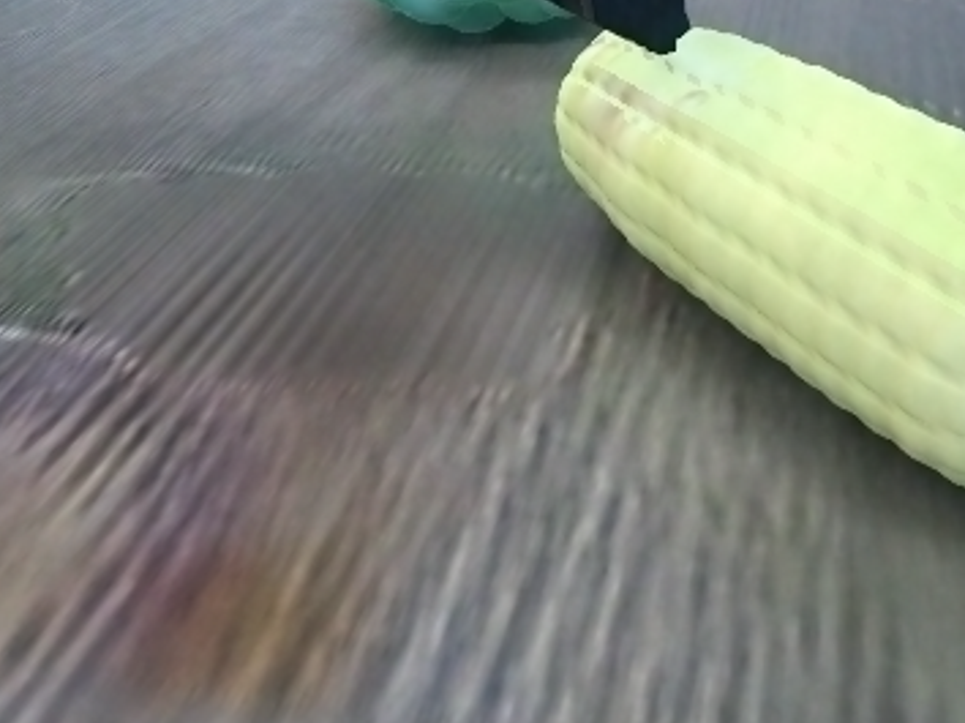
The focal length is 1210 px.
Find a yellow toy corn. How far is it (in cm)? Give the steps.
Location: (718, 145)
Edge pixels: (799, 376), (940, 122)
Size in pixels = √((940 − 799)² + (376 − 122)²) = 291 px
Real size ≈ 3.2 cm
Depth = focal length × real size / size in pixels = 1210 × 3.2 / 291 = 13.3 cm
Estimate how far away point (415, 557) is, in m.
0.127
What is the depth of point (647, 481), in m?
0.135
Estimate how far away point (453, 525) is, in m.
0.131
